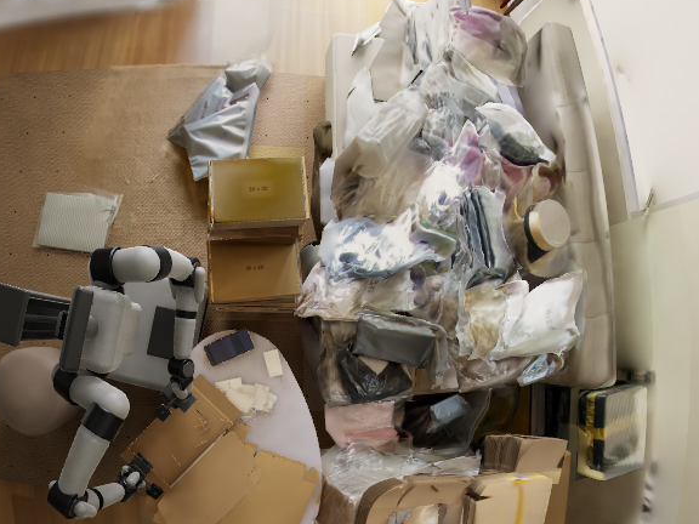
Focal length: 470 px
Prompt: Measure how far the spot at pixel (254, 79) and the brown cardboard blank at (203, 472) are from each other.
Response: That's roughly 5.7ft.

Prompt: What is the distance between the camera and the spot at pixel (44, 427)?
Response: Close to 4.8ft.

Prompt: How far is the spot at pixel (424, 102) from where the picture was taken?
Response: 5.8ft or so.

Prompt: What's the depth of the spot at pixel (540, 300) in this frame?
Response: Its depth is about 5.1ft.

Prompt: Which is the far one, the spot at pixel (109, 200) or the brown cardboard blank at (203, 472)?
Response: My answer is the spot at pixel (109, 200).

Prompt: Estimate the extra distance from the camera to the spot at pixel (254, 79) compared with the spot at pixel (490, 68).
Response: The spot at pixel (254, 79) is farther by 1.2ft.

